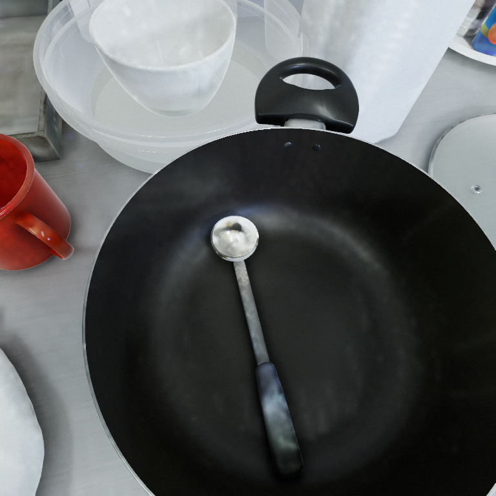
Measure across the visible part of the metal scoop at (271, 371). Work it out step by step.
Physical size ≈ 20.5 cm
Edges: (228, 216), (300, 473)
Size in the image = √((300 - 228)² + (473 - 216)²) = 267 px
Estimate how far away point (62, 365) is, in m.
0.26
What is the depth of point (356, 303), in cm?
28.8
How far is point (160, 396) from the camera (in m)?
0.24
